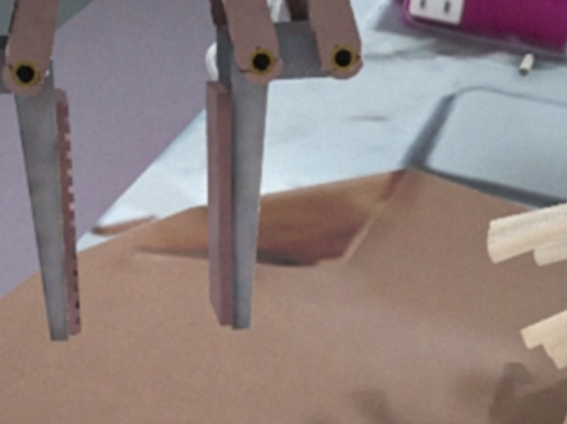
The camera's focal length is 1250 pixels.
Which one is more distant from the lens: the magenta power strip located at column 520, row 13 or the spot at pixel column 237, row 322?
the magenta power strip located at column 520, row 13
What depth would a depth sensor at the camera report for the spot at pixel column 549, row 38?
0.631 meters
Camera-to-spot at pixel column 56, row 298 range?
0.291 meters
